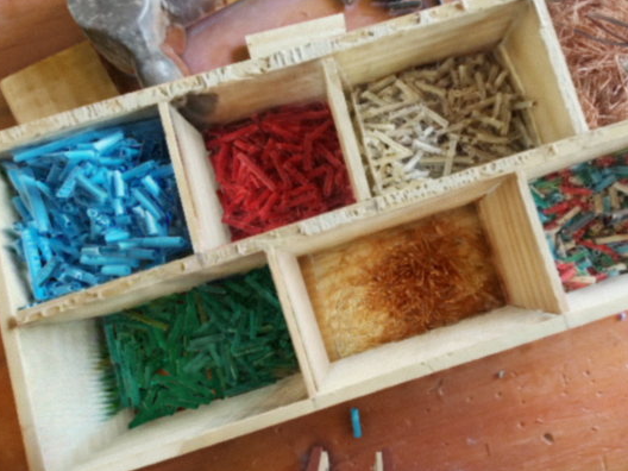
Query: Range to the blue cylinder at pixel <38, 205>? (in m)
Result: The blue cylinder at pixel <38, 205> is at a depth of 0.149 m.
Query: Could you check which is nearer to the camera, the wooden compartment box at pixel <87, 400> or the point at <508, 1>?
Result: From the camera's viewpoint, the closer of the wooden compartment box at pixel <87, 400> and the point at <508, 1> is the point at <508, 1>.
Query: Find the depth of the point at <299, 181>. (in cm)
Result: The point at <299, 181> appears at a camera distance of 15.6 cm.
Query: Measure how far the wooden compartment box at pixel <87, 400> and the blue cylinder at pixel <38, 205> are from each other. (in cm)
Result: Measured point to point, the wooden compartment box at pixel <87, 400> and the blue cylinder at pixel <38, 205> are 8.6 cm apart.
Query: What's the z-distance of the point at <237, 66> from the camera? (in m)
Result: Measured from the camera, the point at <237, 66> is 0.144 m away.
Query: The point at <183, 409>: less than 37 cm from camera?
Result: Yes.
